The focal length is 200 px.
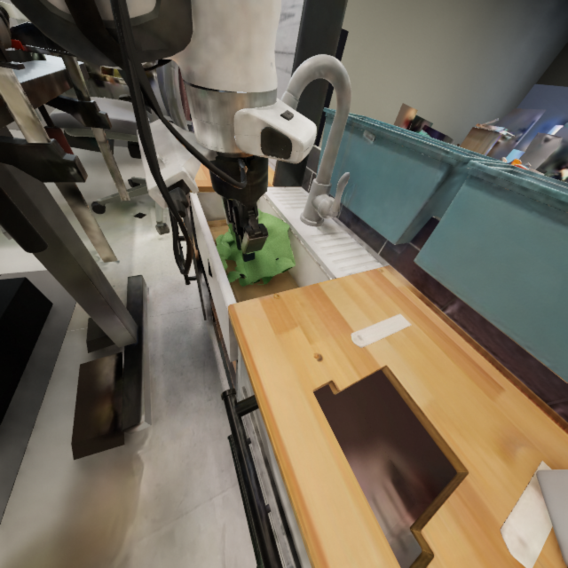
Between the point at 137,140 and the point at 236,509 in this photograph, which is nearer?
the point at 236,509

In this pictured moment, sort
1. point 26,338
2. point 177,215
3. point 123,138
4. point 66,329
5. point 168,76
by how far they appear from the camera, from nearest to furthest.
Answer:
1. point 177,215
2. point 26,338
3. point 66,329
4. point 168,76
5. point 123,138

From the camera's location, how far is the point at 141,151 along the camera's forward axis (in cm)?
19.9

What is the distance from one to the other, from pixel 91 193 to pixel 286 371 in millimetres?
1904

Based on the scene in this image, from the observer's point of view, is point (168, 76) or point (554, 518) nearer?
point (554, 518)

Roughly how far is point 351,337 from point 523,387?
198 millimetres

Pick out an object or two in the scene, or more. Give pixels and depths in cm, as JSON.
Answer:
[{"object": "grey faucet", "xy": [325, 68], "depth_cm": 24.1}]

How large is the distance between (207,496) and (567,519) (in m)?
0.658

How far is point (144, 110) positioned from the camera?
0.104 meters

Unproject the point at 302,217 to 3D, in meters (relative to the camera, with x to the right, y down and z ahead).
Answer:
(0.036, -0.132, 0.397)

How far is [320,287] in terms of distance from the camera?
0.277 m

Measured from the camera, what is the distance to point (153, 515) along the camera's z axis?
0.470 m

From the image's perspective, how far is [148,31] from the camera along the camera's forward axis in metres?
0.128

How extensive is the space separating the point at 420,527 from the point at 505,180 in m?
0.286

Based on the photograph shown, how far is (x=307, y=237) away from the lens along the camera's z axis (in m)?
0.363

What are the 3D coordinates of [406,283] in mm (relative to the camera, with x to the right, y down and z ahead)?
(195, -1, 318)

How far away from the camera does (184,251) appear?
1125mm

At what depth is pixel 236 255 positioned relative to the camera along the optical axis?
417mm
